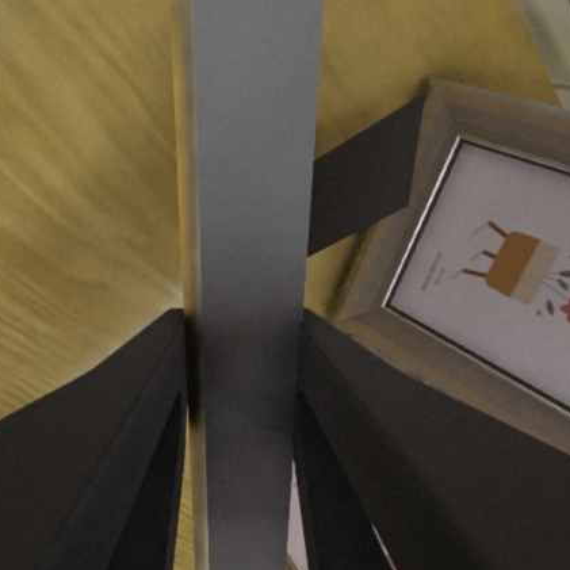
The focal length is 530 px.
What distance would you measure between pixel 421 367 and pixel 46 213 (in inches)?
8.04

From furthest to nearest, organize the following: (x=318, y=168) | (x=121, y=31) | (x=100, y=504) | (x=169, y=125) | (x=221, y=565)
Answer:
(x=169, y=125)
(x=121, y=31)
(x=318, y=168)
(x=221, y=565)
(x=100, y=504)

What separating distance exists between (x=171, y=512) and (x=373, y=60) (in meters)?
0.249

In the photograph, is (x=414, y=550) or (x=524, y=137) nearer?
(x=414, y=550)

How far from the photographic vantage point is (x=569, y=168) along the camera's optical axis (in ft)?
0.812

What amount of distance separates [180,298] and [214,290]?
21.3 centimetres

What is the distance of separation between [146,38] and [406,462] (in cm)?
23.1

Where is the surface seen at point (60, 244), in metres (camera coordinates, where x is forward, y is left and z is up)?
(0.248, 0.109, 0.020)

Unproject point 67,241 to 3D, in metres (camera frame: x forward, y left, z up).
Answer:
(0.248, 0.106, 0.021)

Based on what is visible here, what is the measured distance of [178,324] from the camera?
7.7 centimetres

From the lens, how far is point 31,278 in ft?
0.818

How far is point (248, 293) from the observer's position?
77 millimetres

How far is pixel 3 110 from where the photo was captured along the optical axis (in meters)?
0.215

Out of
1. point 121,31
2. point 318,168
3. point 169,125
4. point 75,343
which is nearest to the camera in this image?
point 318,168

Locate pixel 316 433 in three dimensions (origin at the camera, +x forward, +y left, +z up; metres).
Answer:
(0.081, -0.004, -0.022)

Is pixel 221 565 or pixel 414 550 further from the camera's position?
pixel 221 565

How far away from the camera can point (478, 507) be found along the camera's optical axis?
3.4 cm

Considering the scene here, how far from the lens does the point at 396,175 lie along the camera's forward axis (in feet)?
0.733

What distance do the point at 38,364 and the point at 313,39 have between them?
25.6cm

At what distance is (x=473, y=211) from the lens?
0.908 ft

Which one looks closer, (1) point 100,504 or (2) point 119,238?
(1) point 100,504

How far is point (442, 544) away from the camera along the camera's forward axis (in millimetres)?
34

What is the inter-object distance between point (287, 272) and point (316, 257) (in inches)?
9.07
